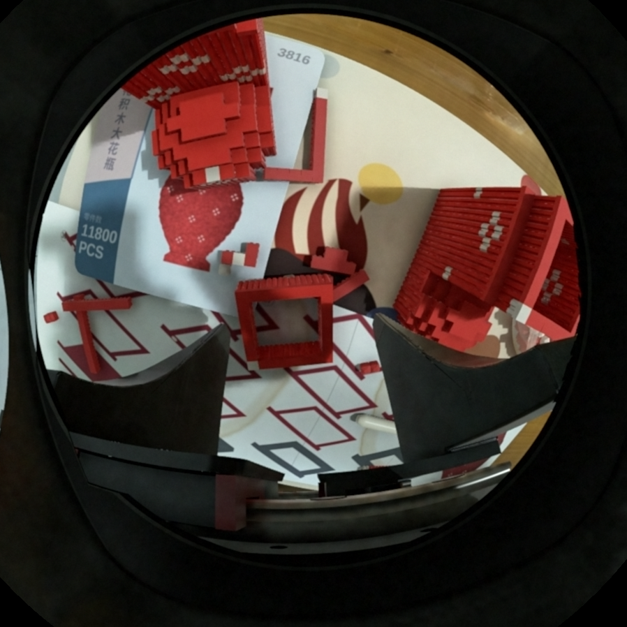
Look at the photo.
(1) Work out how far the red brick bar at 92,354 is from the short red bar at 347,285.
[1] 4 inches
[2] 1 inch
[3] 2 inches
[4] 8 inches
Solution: 4
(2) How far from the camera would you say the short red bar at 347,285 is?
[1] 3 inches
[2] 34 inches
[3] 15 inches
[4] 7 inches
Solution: 4
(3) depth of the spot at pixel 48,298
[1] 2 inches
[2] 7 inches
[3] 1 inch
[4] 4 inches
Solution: 2
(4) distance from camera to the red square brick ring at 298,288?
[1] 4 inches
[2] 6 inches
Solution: 2
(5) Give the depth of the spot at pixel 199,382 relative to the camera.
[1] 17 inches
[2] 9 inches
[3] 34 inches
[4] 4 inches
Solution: 4
